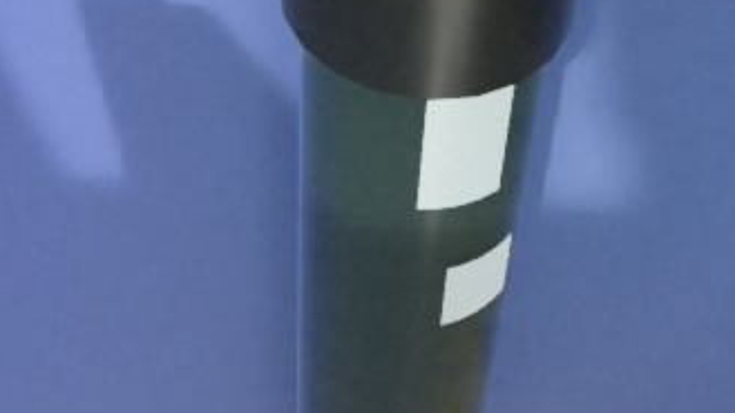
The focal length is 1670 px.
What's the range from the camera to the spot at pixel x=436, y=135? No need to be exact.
10 centimetres

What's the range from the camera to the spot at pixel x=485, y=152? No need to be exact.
10 centimetres

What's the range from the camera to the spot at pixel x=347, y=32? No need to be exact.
10 centimetres

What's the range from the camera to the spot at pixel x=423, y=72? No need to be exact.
10 centimetres

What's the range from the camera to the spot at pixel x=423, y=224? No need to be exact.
11 centimetres

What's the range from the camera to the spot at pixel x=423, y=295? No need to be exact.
12 centimetres

